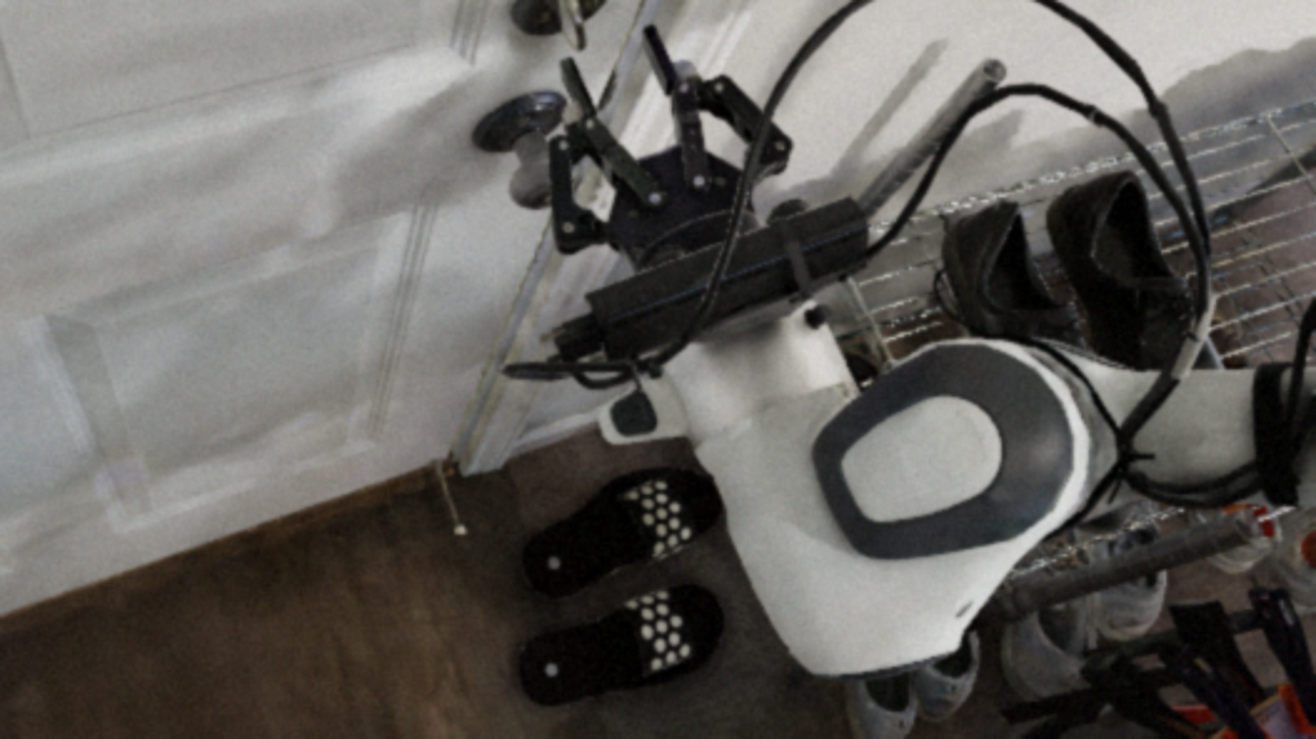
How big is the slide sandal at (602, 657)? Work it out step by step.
Actual span ≈ 28.0 cm
Edges: (522, 687), (724, 614)
Span in the image = √((724 - 522)² + (687 - 614)²) = 215 px
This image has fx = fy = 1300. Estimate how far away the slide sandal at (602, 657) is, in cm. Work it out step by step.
Distance from the camera = focal length × actual span / span in the image = 1300 × 28.0 / 215 = 169.3 cm
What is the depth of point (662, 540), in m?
1.675
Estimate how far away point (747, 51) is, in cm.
90.2
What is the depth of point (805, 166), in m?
1.173
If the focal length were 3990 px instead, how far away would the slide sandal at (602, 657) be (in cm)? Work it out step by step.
Distance from the camera = focal length × actual span / span in the image = 3990 × 28.0 / 215 = 519.6 cm
